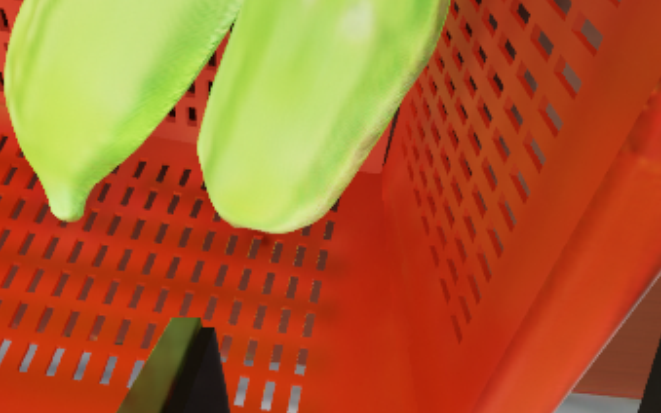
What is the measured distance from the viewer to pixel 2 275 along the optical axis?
184 millimetres

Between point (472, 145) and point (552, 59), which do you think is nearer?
point (552, 59)

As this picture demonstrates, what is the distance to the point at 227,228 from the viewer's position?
0.20 m

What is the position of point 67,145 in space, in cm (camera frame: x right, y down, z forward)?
(-7.0, -1.6, 16.3)

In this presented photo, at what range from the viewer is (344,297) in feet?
0.61

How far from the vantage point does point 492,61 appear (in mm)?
120

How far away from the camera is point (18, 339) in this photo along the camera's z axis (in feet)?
0.57

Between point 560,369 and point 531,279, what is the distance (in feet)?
0.07

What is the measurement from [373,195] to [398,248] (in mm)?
27

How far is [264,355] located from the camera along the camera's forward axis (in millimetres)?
175

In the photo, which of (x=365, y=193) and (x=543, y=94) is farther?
(x=365, y=193)

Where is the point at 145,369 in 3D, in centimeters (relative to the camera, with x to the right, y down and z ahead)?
(-2.3, 2.0, 7.5)

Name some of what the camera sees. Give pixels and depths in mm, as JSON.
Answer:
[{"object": "red plastic basket", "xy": [660, 75], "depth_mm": 71}]

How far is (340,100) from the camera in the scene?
0.14 meters

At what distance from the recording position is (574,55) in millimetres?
90

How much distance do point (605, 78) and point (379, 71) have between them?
60 mm

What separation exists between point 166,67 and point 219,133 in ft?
0.07

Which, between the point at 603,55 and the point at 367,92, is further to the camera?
the point at 367,92
